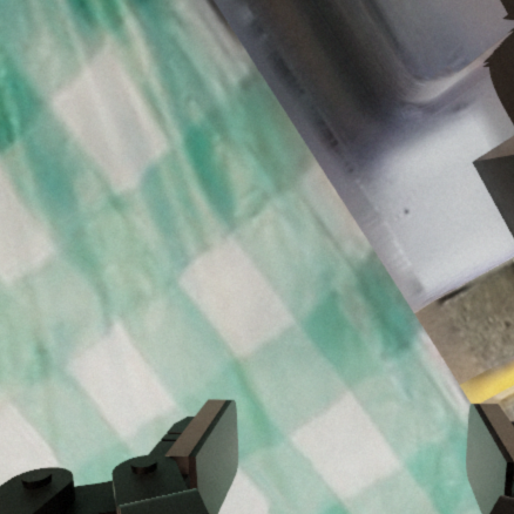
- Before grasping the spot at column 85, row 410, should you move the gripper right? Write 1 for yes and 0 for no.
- 0
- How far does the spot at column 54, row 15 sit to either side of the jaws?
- left: 9.6cm
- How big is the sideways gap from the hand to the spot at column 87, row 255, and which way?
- left: 9.7cm
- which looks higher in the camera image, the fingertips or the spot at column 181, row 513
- the fingertips
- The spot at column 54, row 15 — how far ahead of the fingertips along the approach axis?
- approx. 5.3cm
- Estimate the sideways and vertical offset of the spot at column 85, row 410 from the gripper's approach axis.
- left: 10.6cm; down: 1.9cm
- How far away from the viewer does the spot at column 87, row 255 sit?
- approx. 20.3cm
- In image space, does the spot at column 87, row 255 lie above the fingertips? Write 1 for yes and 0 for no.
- 1
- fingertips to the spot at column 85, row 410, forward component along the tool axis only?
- approx. 6.2cm
